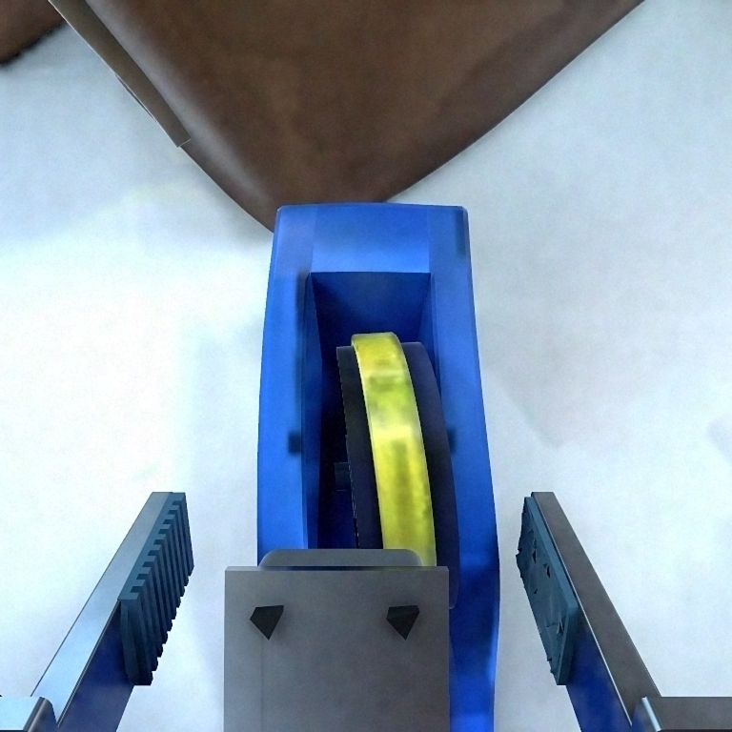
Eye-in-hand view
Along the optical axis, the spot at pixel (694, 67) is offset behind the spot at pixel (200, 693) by 9.0 cm.
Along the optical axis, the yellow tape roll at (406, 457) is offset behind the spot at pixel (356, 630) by 7.2 cm.
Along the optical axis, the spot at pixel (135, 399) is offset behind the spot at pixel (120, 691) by 13.0 cm.
